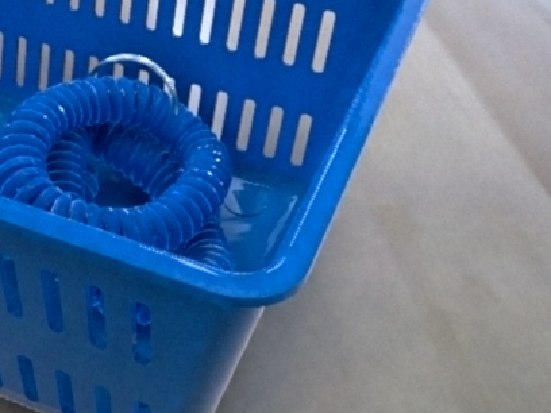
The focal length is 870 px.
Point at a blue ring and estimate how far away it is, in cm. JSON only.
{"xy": [147, 220], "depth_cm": 16.9}
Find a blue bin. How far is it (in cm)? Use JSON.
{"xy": [200, 313], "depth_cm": 11.4}
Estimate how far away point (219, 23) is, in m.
0.208
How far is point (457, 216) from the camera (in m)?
0.218
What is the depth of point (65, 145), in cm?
18.9
